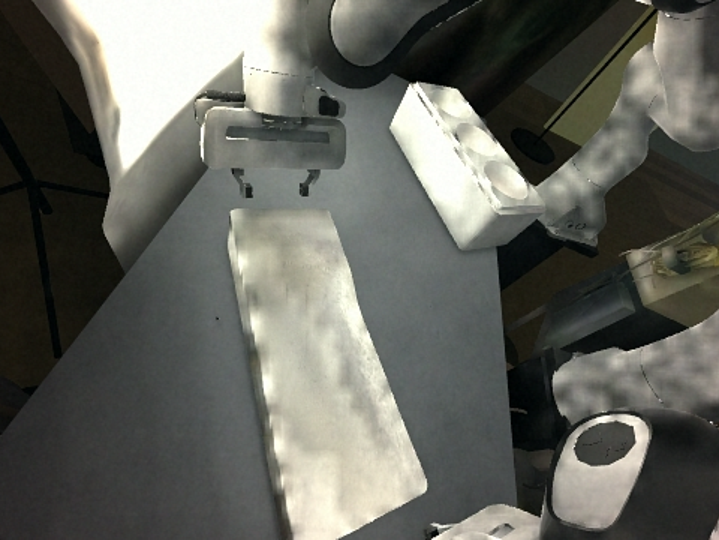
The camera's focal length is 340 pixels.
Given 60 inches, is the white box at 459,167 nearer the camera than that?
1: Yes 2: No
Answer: 1
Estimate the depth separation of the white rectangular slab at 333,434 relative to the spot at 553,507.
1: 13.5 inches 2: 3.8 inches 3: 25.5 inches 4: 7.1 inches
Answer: 4
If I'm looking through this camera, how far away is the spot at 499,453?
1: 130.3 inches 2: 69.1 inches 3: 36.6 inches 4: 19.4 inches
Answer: 4
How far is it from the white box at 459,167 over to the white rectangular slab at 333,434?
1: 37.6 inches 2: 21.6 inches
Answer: 2
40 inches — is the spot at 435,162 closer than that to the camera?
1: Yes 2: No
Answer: 1
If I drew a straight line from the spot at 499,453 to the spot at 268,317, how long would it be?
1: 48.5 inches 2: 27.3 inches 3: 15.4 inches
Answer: 3
